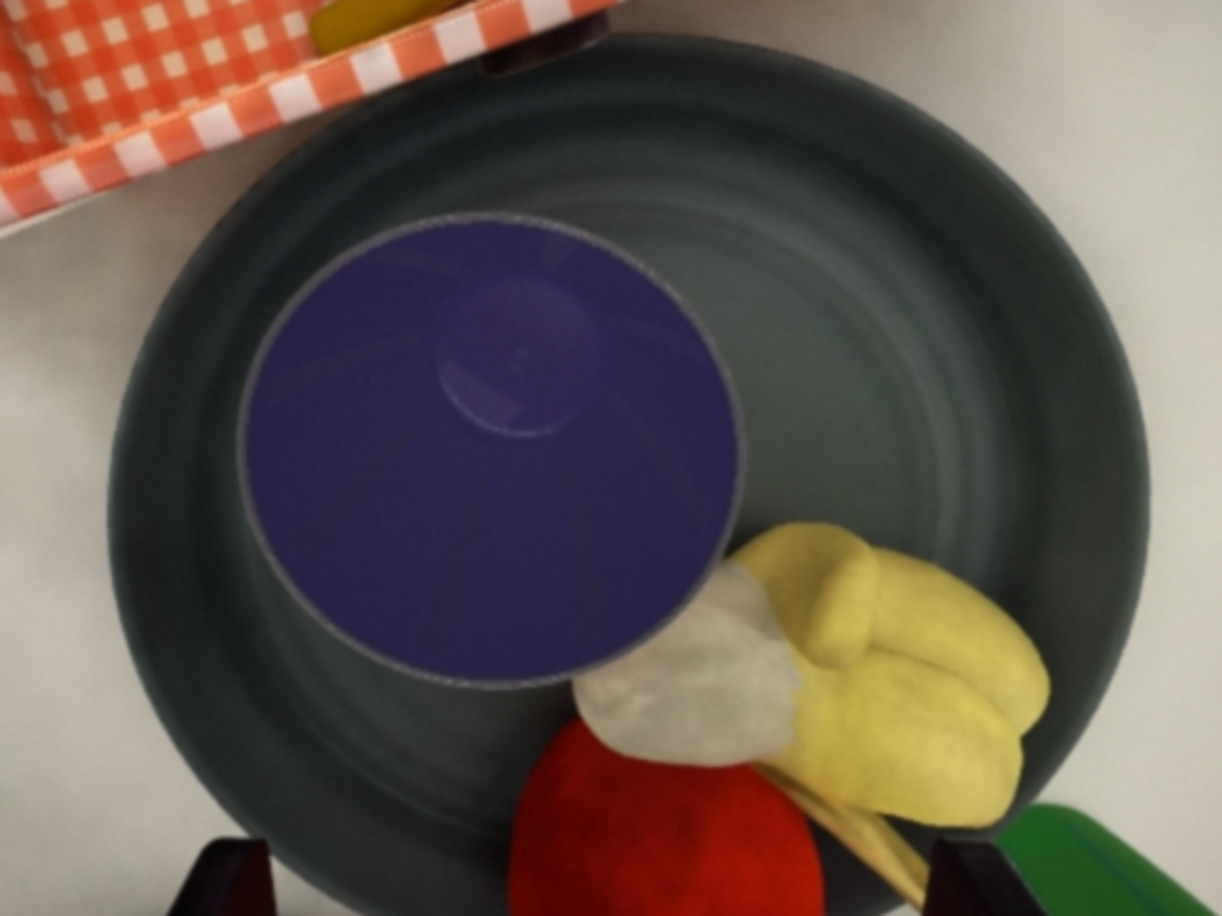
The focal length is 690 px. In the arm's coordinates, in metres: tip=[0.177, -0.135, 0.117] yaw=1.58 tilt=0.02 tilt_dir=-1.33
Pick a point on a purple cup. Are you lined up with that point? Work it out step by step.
Purple cup: pixel (576, 409)
Where the gripper would land: (578, 538)
Error right in the image ≈ -0.001 m
Error up in the image ≈ 0.033 m
Image right, in the arm's axes = (cos(yaw), sin(yaw)) = (cos(1.58), sin(1.58)) = (-0.009, 1.000)
Image up, in the arm's axes = (-sin(yaw), cos(yaw)) = (-1.000, -0.009)
Move = error right × image right + error up × image up = -0.001 × (-0.009, 1.000) + 0.033 × (-1.000, -0.009) = (-0.033, -0.001) m
Target = tip + move = (0.177, -0.135) + (-0.033, -0.001) = (0.144, -0.136) m
Distance to move = √((-0.033)² + (-0.001)²) = 0.033 m
Lined up (within 0.02 m)? 0.033 ≥ 0.02, so no
